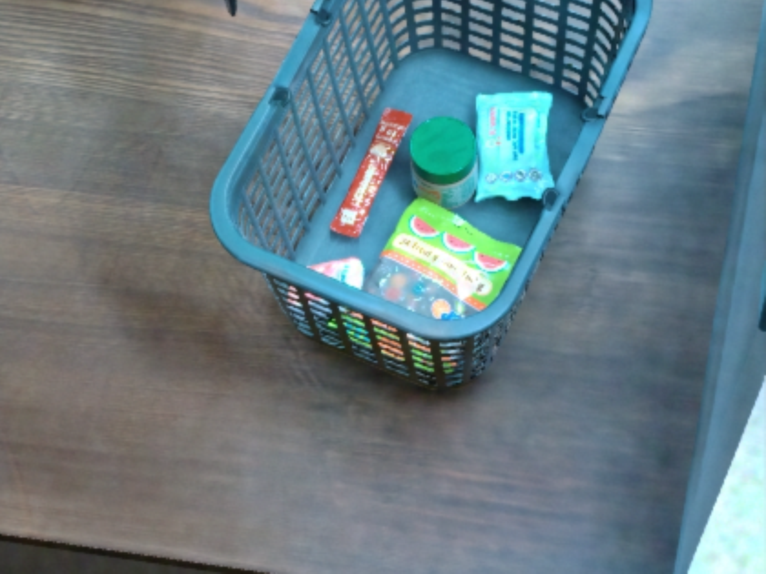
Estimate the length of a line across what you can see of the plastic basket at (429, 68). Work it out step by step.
True size ≈ 30.5 cm
Opposite edges: (284, 57), (572, 194)
Apparent size = √((572 − 284)² + (194 − 57)²) = 319 px
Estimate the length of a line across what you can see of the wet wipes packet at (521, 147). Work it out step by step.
True size ≈ 7.1 cm
Opposite edges: (477, 147), (546, 147)
Apparent size = 546 − 477 = 69 px
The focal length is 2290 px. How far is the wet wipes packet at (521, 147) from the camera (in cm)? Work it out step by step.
Distance from the camera = focal length × true size / apparent size = 2290 × 7.1 / 69 = 235.6 cm
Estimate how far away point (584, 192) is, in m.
2.377
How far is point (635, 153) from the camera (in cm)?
238.8
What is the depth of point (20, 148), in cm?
248.8
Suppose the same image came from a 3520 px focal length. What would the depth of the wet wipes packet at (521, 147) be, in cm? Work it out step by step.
Distance from the camera = focal length × true size / apparent size = 3520 × 7.1 / 69 = 362.2 cm
